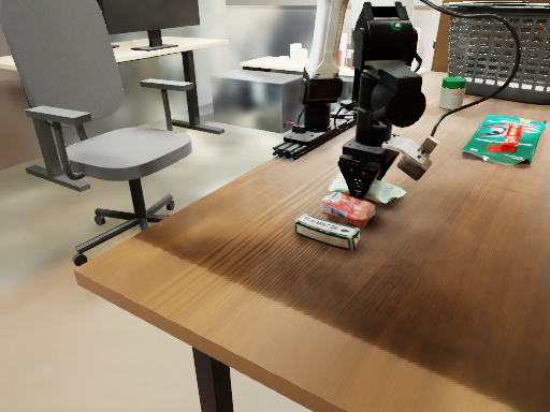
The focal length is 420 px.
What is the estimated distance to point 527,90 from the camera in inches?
50.04

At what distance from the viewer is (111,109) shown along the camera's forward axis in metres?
1.957

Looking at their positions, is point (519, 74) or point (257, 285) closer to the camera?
point (257, 285)

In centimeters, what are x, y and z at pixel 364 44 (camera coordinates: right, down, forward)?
(12.8, -23.1, 60.1)

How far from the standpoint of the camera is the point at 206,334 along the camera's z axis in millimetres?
454

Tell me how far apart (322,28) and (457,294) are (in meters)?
0.572

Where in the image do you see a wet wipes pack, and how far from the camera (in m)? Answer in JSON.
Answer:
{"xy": [378, 187], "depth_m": 0.713}

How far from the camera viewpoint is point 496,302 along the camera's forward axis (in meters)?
0.493

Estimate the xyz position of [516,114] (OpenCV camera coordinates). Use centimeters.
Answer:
(69.0, -26.3, 120.5)

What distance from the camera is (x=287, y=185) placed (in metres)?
0.797

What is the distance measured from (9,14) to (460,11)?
157.5cm

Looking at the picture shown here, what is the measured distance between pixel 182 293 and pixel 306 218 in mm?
219

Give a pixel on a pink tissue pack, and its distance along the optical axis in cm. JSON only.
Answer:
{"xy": [357, 215], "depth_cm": 64.1}

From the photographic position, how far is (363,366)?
1.352ft

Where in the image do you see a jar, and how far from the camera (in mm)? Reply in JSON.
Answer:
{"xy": [449, 98], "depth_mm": 1235}

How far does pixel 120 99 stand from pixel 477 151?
1645 millimetres

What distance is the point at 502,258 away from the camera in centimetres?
57.2

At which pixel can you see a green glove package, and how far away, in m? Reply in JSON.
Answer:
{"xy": [496, 132], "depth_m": 1.006}

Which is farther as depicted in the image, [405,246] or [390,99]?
[405,246]

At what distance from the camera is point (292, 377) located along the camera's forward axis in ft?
1.320

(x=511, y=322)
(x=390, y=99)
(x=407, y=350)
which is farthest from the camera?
(x=390, y=99)
